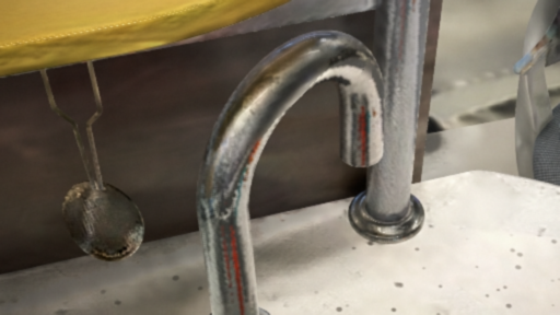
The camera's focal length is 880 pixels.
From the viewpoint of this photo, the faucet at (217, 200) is 0.299 meters away.
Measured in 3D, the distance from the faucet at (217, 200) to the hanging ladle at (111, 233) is 0.122 meters.
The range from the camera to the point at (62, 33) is 0.223 meters.
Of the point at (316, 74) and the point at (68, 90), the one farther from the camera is the point at (68, 90).
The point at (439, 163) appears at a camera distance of 1.373 meters.
